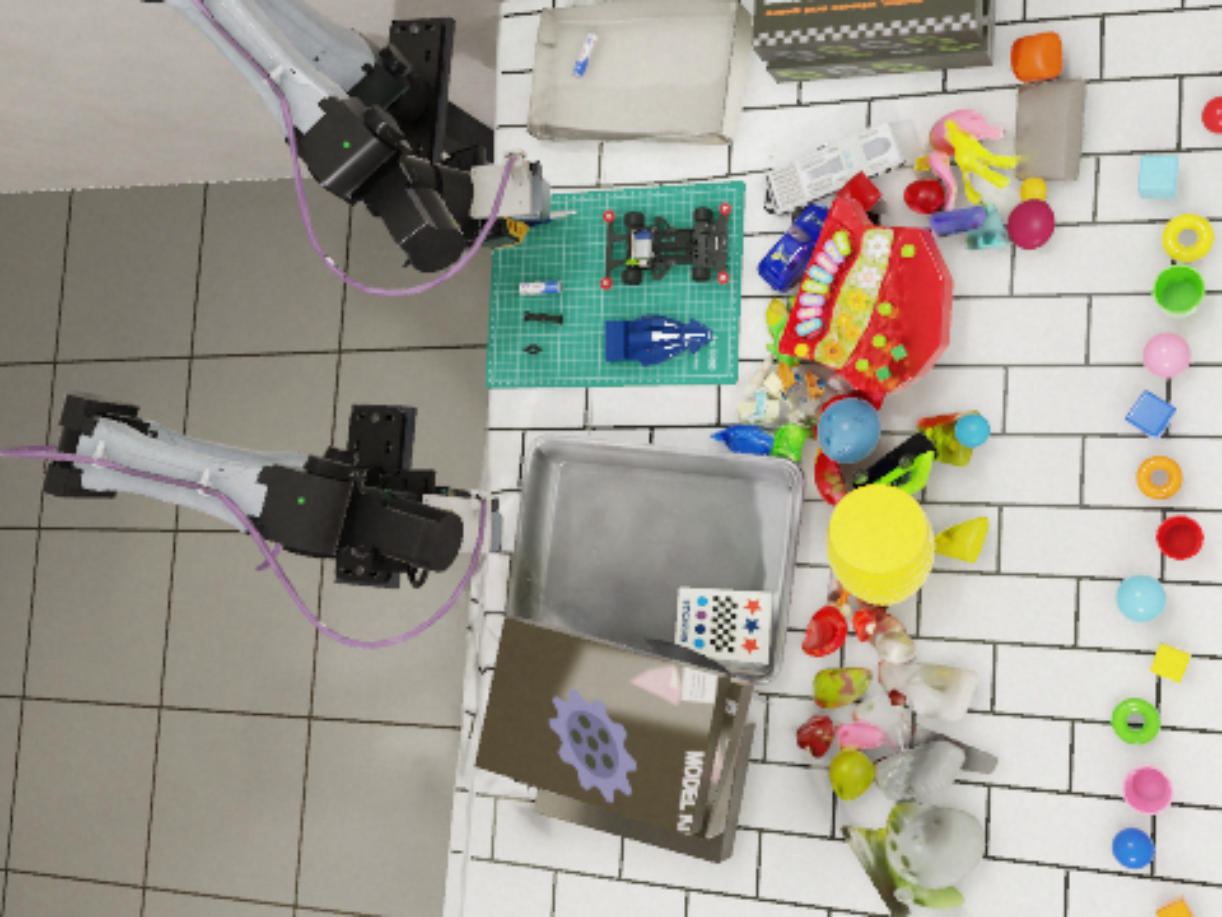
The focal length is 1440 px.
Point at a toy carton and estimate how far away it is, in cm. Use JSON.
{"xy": [586, 747], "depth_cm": 136.4}
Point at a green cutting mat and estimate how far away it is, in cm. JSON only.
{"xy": [561, 362], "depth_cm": 159.3}
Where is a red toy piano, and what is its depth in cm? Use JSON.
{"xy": [869, 294], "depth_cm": 140.2}
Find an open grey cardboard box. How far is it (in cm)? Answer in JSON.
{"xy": [663, 52], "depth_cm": 158.5}
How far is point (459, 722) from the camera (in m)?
2.46
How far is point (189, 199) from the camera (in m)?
2.77
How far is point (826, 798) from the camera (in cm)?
144.3
